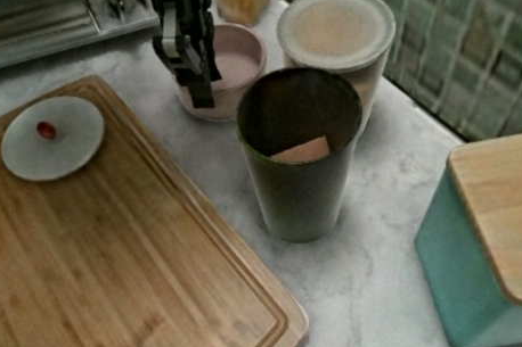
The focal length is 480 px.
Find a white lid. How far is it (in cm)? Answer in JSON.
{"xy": [78, 135], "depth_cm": 52.4}
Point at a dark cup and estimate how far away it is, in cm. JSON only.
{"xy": [304, 192], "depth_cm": 36.7}
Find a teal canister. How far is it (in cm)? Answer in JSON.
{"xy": [487, 323], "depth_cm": 33.8}
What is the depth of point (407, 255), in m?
0.46
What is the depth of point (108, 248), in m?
0.46
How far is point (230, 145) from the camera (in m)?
0.54
